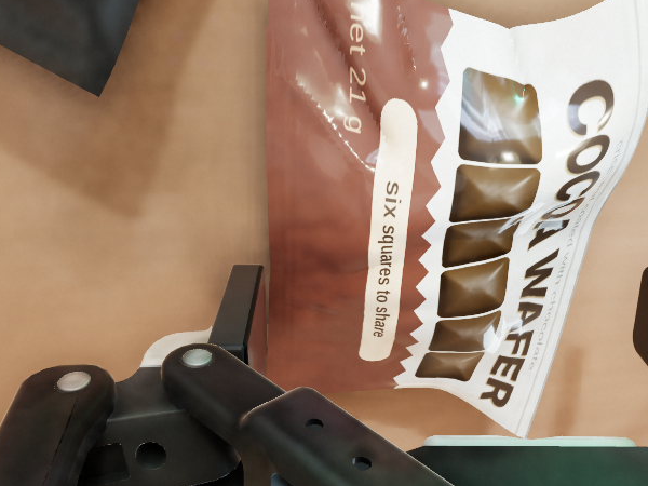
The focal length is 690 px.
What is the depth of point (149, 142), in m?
0.14
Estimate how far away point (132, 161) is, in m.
0.15
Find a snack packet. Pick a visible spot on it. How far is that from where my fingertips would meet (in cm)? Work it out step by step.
Where the fingertips would meet: at (441, 274), depth ≈ 17.1 cm
Snack packet: at (385, 108), depth ≈ 13.7 cm
Ahead = object depth − fingertip depth = 13.7 − 17.1 = -3.4 cm
Right of the fingertips ≈ -1.6 cm
Down from the fingertips ≈ -3.5 cm
Distance = √(ahead² + right² + down²) = √((-3.4)² + (-1.6)² + (-3.5)²) = 5.1 cm
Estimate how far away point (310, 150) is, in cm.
14.0
